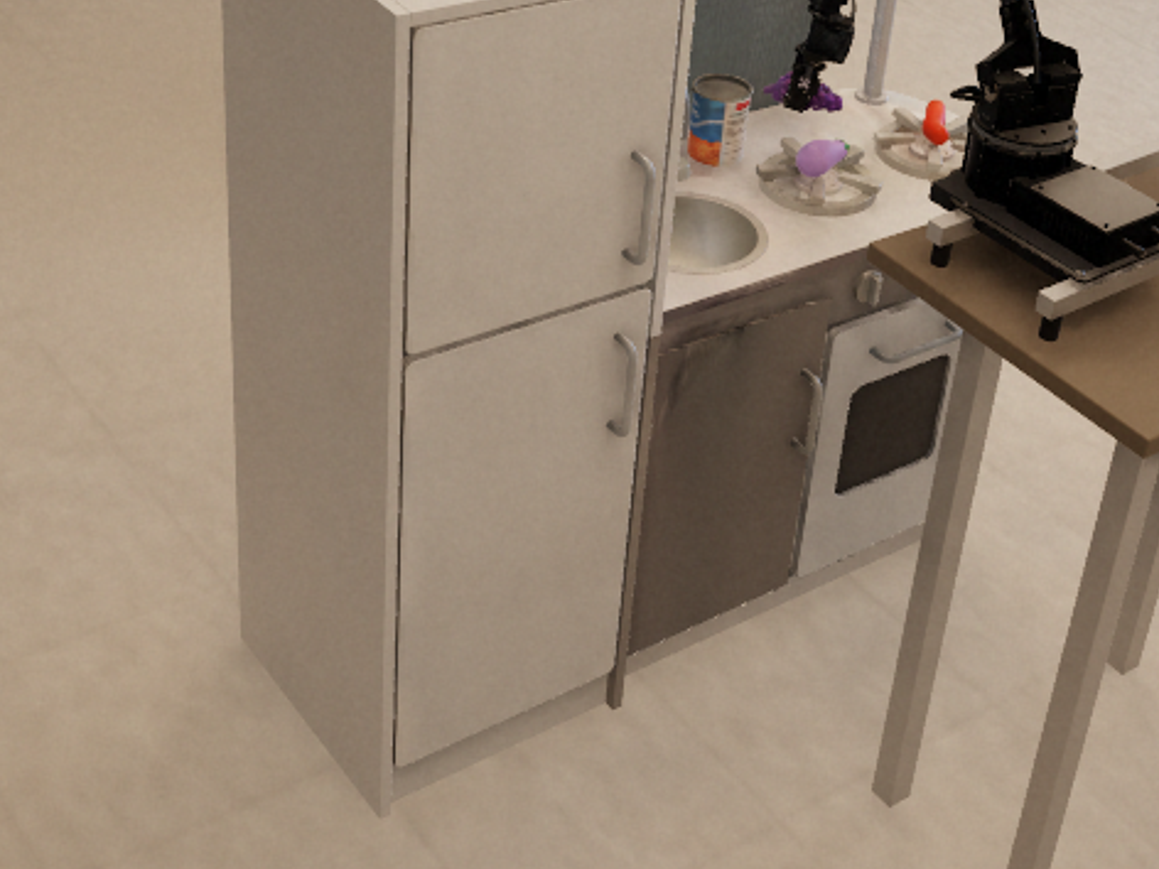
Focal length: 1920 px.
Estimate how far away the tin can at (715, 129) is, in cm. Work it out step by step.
True size ≈ 10.3 cm
Edges: (710, 164), (724, 73)
Apparent size = √((724 - 710)² + (164 - 73)²) = 92 px
Distance from the camera = focal length × true size / apparent size = 1920 × 10.3 / 92 = 215.0 cm
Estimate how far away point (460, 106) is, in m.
1.545
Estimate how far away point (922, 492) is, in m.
2.285
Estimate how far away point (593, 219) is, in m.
1.702
